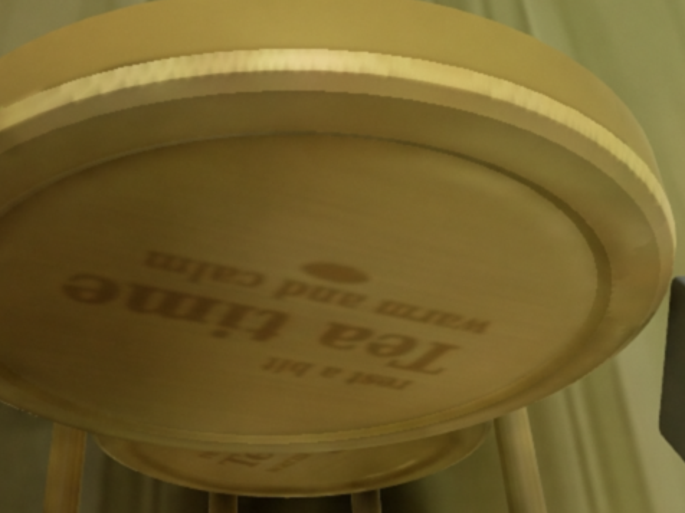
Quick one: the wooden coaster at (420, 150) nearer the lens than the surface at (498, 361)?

yep

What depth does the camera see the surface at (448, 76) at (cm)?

around 6 centimeters

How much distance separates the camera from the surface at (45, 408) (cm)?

around 10 centimeters

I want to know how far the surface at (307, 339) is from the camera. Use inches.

around 4 inches

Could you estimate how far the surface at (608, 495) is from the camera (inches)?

around 9 inches

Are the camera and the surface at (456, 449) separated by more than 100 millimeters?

yep

